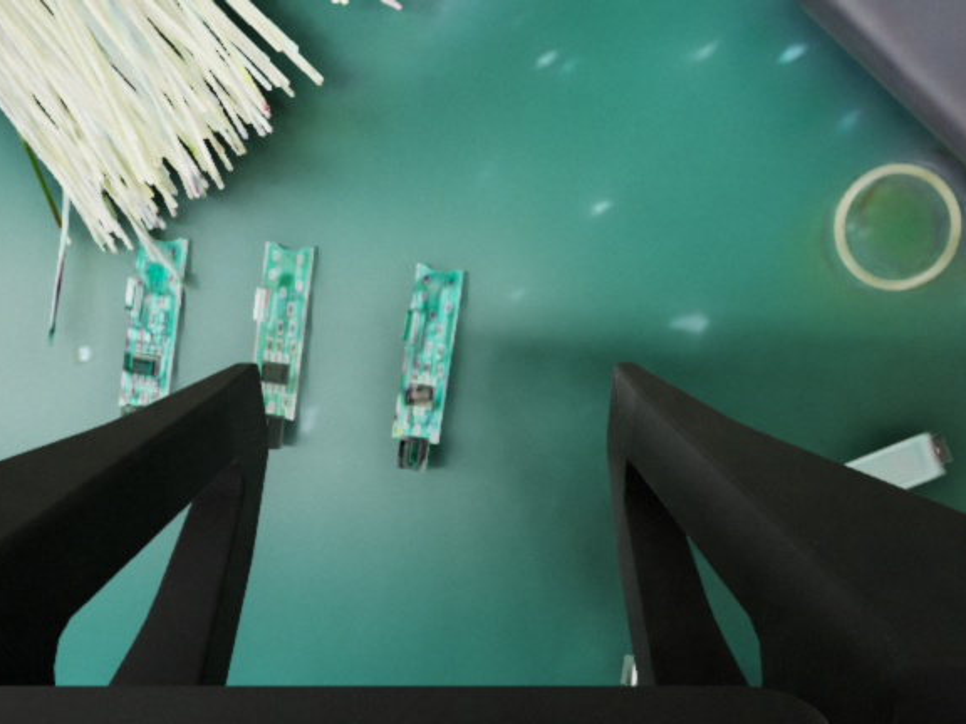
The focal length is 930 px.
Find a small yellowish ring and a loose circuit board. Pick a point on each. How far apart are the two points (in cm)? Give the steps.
Small yellowish ring: at (928, 176), depth ≈ 16.3 cm
Loose circuit board: at (413, 416), depth ≈ 16.7 cm
Gap across the image ≈ 10.0 cm
Depth gap = 16.7 − 16.3 = 0.4 cm
Total distance = √(gap across the image² + depth gap²) = √(10.0² + 0.4²) = 10.0 cm
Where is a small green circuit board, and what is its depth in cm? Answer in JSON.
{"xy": [272, 362], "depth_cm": 16.6}
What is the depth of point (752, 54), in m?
0.163
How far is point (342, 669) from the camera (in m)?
0.173
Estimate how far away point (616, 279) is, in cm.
16.7
